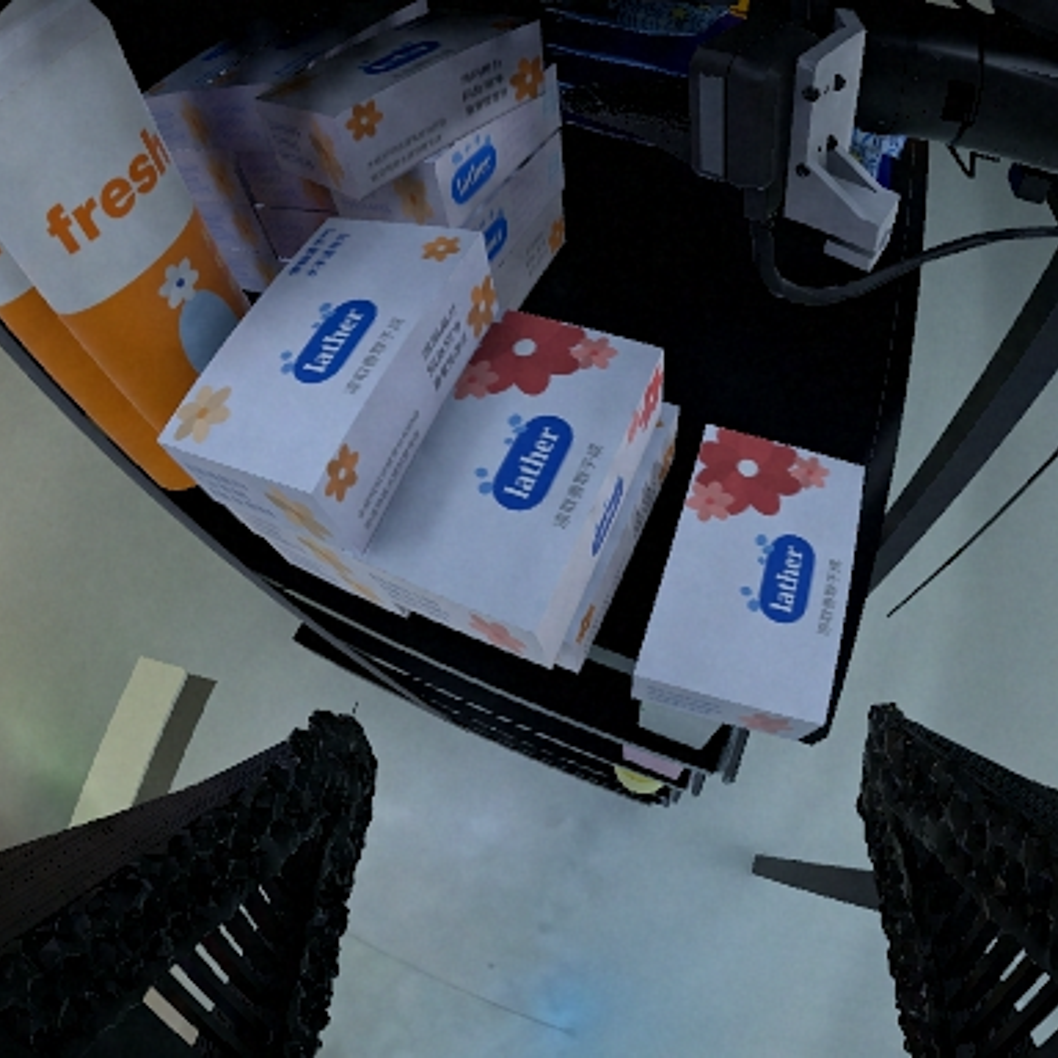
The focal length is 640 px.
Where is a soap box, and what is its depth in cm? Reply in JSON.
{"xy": [486, 478], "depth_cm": 17.4}
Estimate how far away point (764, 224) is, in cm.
18.0
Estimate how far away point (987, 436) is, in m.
0.560
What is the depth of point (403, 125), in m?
0.178
